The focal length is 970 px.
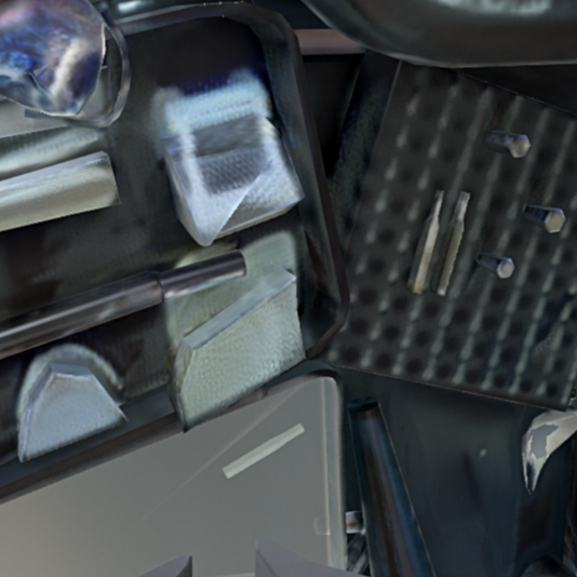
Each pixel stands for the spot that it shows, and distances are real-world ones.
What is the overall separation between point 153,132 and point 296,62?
0.034 metres

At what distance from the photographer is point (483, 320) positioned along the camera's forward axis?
0.282 meters

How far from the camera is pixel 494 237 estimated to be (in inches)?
10.82

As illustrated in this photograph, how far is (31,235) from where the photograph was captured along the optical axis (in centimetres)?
20.0

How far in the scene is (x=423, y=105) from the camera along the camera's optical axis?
0.251 m

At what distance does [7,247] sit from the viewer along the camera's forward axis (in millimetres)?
199

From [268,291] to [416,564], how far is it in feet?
0.356

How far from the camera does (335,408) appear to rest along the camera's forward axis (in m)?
0.253

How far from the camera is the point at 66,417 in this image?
20.8cm

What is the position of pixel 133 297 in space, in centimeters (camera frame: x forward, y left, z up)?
(20.7, 3.3, -0.2)

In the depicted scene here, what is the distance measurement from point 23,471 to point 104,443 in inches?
0.71

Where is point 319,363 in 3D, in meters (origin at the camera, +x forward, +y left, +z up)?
(0.246, -0.008, -0.018)

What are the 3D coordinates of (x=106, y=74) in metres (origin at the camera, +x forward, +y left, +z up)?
(0.191, 0.037, 0.043)

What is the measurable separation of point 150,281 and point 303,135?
1.83 inches

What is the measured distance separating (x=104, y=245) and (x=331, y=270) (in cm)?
5.4

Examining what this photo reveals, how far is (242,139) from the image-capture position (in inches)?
8.18

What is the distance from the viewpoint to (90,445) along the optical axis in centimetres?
21.4
